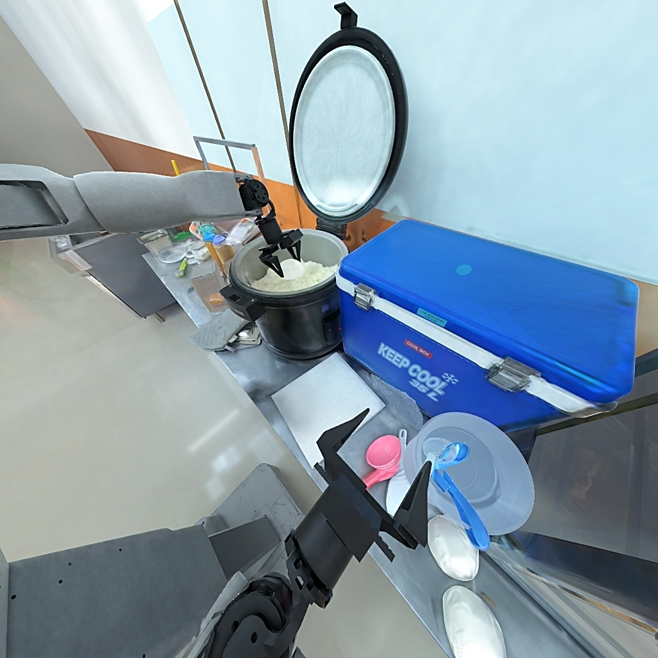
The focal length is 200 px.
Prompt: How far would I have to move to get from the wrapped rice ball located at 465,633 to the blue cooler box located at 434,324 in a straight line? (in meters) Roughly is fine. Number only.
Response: 0.53

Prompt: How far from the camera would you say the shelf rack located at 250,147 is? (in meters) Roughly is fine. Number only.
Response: 0.72

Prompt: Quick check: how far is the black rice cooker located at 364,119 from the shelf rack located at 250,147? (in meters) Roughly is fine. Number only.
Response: 0.46

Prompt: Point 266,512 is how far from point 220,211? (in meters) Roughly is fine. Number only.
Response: 1.24

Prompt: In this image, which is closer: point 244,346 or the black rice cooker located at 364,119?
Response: black rice cooker located at 364,119

